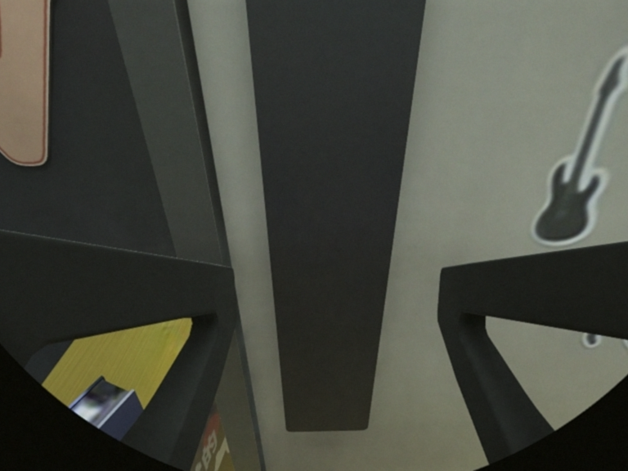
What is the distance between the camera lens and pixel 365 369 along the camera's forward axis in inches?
4.38

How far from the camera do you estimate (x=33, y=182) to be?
630mm

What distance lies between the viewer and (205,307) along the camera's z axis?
0.071 metres

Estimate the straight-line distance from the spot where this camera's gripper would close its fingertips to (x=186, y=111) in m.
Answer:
0.064

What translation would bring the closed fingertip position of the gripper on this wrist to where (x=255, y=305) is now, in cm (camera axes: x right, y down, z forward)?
(-2.9, 1.3, 5.2)

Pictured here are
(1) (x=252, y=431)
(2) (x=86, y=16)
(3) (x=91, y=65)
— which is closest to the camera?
(1) (x=252, y=431)

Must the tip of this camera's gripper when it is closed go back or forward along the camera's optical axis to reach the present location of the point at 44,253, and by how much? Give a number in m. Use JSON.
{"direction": "back", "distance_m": 0.058}

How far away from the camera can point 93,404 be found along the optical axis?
0.365 meters

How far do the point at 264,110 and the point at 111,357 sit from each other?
0.782 metres

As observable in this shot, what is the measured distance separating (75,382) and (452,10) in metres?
0.799

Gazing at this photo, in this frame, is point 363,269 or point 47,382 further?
point 47,382

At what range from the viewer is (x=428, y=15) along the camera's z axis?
89 millimetres

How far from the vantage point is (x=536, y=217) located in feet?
0.398

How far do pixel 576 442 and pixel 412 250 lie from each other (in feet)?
0.387

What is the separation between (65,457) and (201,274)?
2.18 inches

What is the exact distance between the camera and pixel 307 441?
0.657 feet

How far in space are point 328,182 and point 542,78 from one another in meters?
0.070

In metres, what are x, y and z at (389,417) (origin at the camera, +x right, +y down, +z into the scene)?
(0.040, 0.095, 0.188)

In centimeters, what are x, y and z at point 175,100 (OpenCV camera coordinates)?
(-3.7, -3.6, 9.9)

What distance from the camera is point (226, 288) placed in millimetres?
84

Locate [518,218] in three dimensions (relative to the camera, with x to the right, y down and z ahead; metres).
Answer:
(0.070, -0.006, 0.121)

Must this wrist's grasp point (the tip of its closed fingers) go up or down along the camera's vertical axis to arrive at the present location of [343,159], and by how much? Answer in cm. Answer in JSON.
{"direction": "up", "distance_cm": 3.0}

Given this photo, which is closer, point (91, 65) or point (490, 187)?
point (490, 187)

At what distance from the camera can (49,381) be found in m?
0.667

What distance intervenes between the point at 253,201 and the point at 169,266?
2.50 inches

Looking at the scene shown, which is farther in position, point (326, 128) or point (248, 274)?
point (248, 274)

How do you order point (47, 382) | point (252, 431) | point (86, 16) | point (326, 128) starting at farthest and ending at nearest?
point (47, 382)
point (86, 16)
point (252, 431)
point (326, 128)
